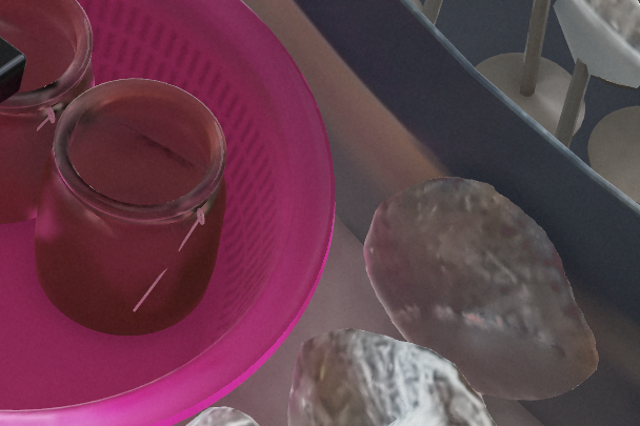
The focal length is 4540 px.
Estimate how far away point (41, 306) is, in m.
2.102
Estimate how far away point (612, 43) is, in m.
2.027
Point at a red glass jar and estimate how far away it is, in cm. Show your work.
Location: (137, 151)
Opposite edges: (113, 334), (149, 80)
Size in the image = sqrt((149 - 113)**2 + (334 - 80)**2) = 257 px
True size ~ 11.9 cm
Distance from the camera = focal length * true size / size in the image = 4540 * 11.9 / 257 = 210.2 cm
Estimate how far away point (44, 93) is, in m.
2.049
